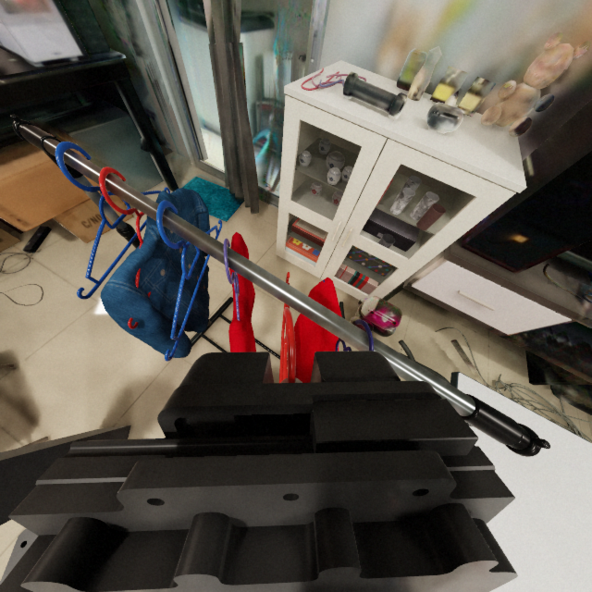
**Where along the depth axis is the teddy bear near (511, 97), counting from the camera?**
about 0.657 metres

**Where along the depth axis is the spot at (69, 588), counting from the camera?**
about 0.025 metres

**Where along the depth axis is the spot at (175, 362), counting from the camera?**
about 1.019 metres

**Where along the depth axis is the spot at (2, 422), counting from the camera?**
about 0.820 metres

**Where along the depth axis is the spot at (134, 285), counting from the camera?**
about 0.325 metres

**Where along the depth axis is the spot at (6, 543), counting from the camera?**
about 0.680 metres

